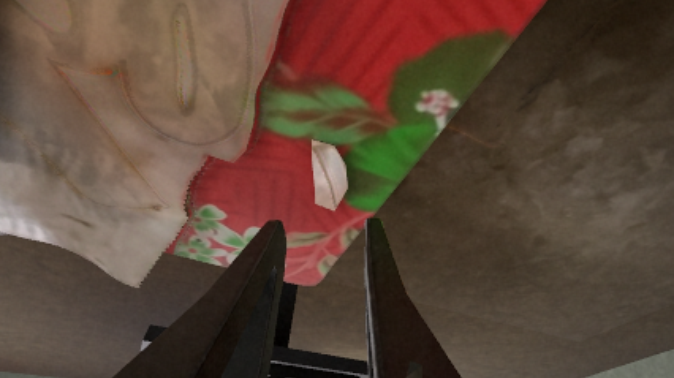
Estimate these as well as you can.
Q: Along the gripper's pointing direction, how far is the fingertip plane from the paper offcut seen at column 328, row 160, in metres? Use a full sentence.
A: The gripper's remaining advance to be level with the paper offcut seen at column 328, row 160 is 0.028 metres.
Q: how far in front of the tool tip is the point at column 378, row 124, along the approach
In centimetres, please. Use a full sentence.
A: Depth-wise, along the approach, the point at column 378, row 124 lies in front of the fingers by 3.1 centimetres.
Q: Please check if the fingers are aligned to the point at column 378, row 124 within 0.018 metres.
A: no
